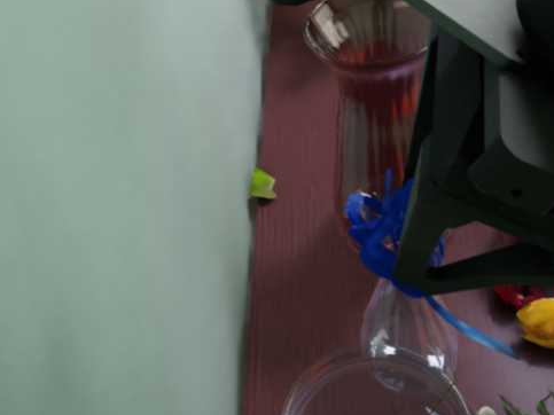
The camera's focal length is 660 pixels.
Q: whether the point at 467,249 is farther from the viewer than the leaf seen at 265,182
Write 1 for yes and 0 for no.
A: 0
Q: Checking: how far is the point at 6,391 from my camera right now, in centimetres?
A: 22.0cm
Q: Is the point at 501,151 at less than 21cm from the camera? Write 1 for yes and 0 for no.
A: 1
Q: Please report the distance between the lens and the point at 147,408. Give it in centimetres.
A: 34.4cm
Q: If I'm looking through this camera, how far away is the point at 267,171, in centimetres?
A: 67.6cm
